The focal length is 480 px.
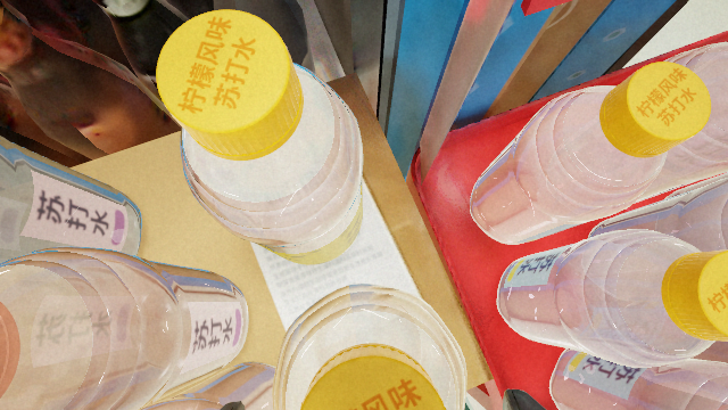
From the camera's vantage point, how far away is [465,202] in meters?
0.362

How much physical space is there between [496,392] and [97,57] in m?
0.346

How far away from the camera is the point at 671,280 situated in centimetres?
16.9

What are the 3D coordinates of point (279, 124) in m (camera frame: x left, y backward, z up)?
(0.020, -0.111, 0.019)

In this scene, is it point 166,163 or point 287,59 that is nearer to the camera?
point 287,59

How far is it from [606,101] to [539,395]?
233mm

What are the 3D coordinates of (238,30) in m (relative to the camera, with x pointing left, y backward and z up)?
(0.028, -0.107, 0.039)

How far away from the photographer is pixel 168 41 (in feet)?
0.349

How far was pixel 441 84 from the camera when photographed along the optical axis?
0.822ft

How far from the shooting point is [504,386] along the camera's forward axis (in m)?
0.336

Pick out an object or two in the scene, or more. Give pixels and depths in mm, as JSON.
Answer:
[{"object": "yellow cap bottle", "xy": [535, 194], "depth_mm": 230}]

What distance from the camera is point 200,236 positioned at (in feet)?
0.974

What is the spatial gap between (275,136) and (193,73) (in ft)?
0.074

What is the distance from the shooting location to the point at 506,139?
1.219 feet

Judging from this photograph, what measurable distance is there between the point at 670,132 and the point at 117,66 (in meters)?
0.329

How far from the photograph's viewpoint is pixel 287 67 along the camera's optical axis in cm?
10.5

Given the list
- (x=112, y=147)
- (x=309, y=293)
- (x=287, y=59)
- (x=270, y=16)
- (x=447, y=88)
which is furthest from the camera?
(x=112, y=147)

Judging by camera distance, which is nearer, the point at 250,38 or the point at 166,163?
the point at 250,38
